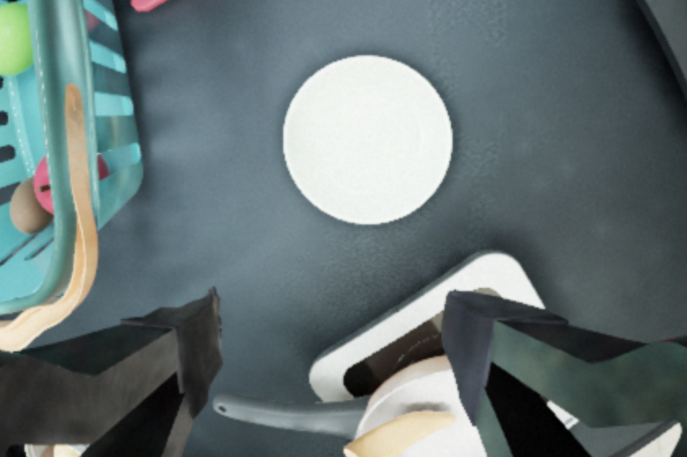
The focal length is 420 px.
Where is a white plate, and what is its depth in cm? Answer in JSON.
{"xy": [398, 140], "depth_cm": 24.4}
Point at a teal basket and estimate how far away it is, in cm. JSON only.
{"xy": [57, 126], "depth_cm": 14.4}
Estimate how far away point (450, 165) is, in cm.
24.4
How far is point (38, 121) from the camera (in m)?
0.279
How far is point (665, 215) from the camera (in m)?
0.224
